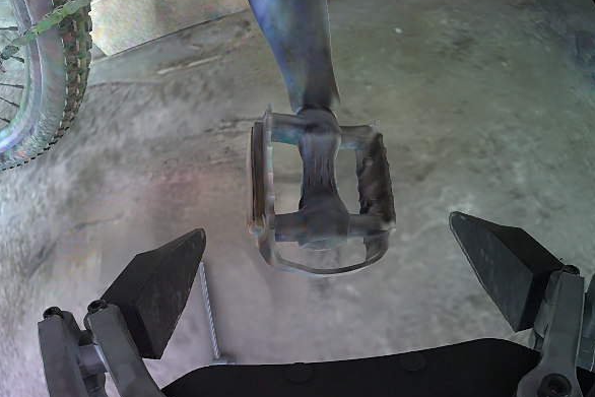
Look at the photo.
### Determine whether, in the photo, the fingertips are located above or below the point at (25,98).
below

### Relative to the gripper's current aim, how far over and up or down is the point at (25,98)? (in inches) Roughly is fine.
left 12 in, then up 3 in

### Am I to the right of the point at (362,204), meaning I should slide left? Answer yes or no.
no

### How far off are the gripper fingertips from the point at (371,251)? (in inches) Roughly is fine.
approx. 2 in

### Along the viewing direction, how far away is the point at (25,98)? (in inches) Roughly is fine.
approx. 10 in

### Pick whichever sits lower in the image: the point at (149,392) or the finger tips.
the point at (149,392)

